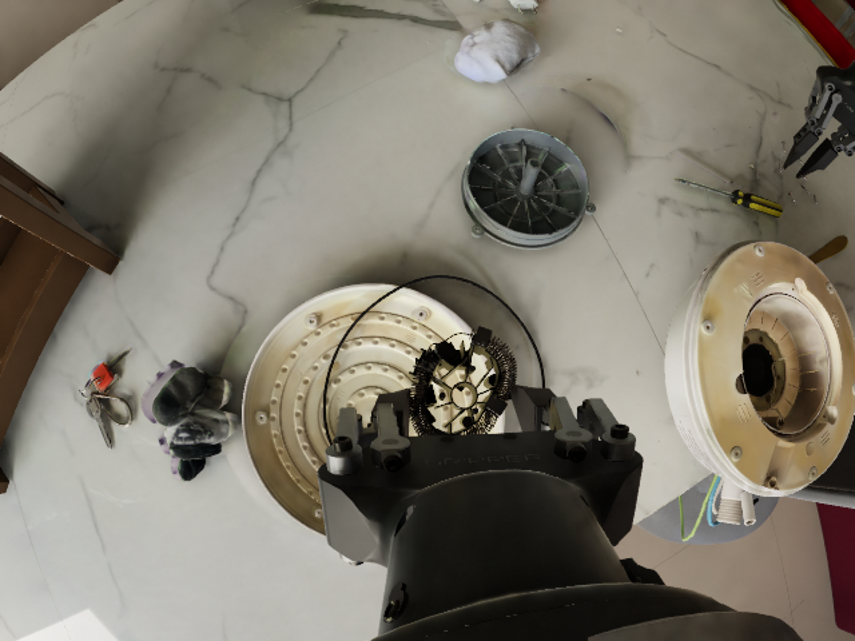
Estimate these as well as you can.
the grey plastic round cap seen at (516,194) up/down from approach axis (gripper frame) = up 5in
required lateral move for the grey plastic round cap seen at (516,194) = right
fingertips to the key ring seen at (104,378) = 13in
